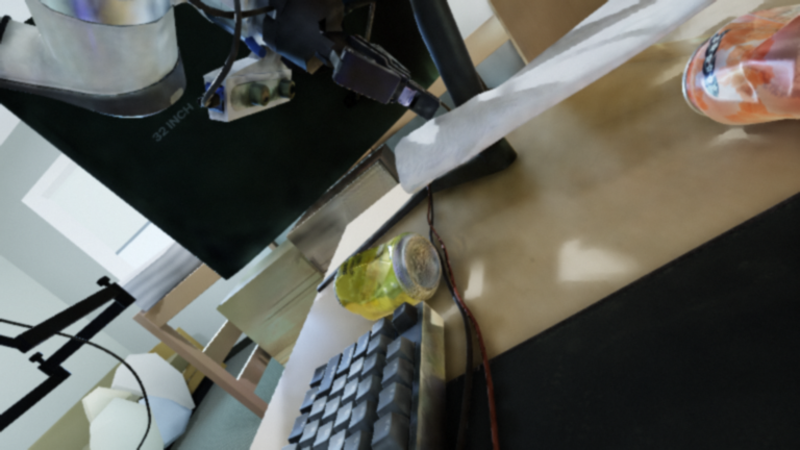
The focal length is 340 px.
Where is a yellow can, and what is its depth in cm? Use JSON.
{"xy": [413, 261], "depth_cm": 32.8}
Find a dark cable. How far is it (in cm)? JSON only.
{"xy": [464, 429], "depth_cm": 18.5}
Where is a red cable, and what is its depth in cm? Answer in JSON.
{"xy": [493, 416], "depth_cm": 17.9}
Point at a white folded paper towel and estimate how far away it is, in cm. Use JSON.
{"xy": [630, 30], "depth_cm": 25.6}
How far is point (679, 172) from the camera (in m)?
0.233
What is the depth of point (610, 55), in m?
0.251
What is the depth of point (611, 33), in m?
0.276
